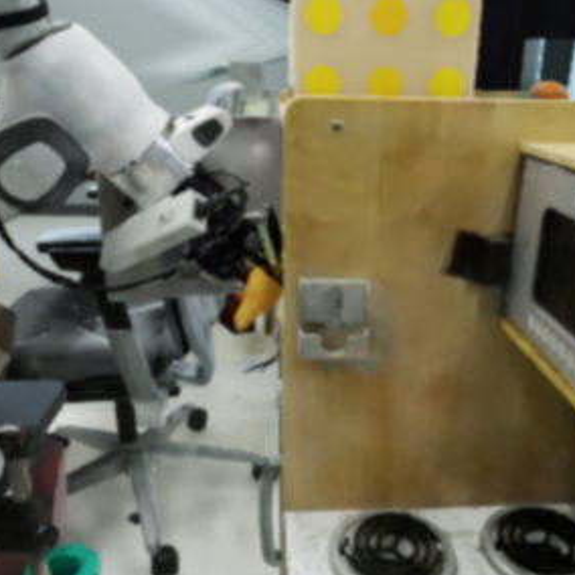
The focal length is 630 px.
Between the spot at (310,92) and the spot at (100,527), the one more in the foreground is the spot at (310,92).
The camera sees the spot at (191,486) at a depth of 66.0 in.
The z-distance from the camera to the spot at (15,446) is 21.7 in.
